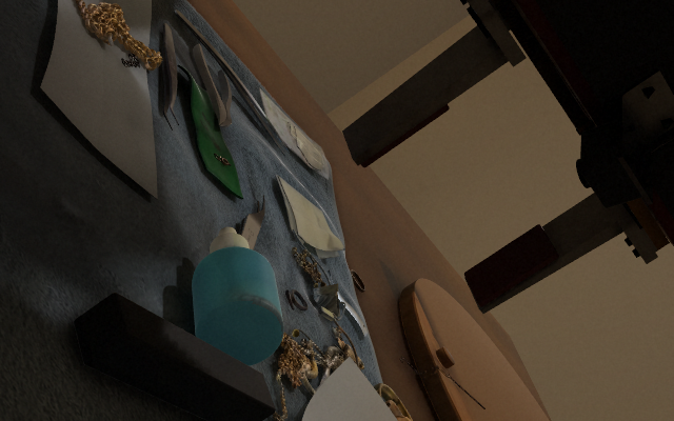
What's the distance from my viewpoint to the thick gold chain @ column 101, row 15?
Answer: About 55.4 centimeters.
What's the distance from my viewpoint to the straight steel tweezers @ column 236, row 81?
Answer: About 73.4 centimeters.
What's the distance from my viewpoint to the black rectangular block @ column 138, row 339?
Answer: About 34.6 centimeters.
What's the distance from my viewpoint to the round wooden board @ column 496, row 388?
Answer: About 91.0 centimeters.
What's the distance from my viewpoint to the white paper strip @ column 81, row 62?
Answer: About 49.3 centimeters.
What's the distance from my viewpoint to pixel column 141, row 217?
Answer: About 46.3 centimeters.
